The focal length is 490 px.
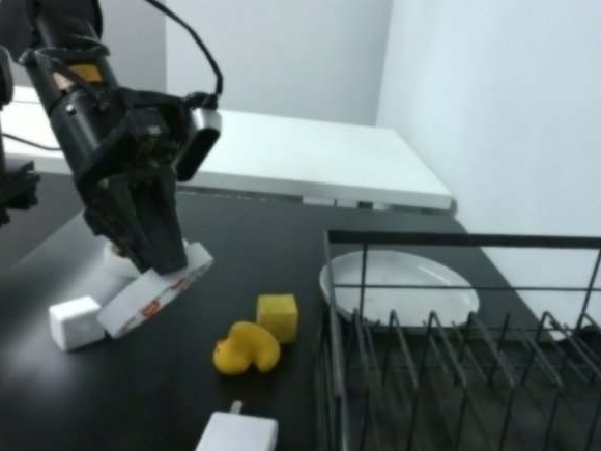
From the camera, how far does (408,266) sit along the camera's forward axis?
0.63 meters

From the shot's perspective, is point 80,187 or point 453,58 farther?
point 453,58

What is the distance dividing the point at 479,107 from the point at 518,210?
0.27m

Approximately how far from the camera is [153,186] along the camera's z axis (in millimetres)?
371

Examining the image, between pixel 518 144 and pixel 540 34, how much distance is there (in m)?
0.15

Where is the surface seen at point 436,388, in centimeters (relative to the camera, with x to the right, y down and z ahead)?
(11.9, 13.9, 40.2)

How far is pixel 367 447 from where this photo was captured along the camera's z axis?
0.34 m

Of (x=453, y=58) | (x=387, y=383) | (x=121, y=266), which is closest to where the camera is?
(x=387, y=383)

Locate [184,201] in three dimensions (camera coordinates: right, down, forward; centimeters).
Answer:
(-17.9, -3.8, 82.6)

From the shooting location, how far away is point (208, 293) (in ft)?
1.82

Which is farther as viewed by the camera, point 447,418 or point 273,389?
point 273,389

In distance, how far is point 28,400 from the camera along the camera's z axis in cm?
39.1

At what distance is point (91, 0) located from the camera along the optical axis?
0.43 m

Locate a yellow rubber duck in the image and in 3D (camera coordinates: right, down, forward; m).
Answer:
(255, 349), at (-0.034, 0.105, 0.419)

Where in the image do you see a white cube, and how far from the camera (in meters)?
(68, 318), 0.437 meters

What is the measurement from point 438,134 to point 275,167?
402 millimetres

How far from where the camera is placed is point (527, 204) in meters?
0.65

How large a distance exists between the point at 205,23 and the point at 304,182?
1.28 meters

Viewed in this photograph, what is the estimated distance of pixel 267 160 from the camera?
1039 millimetres
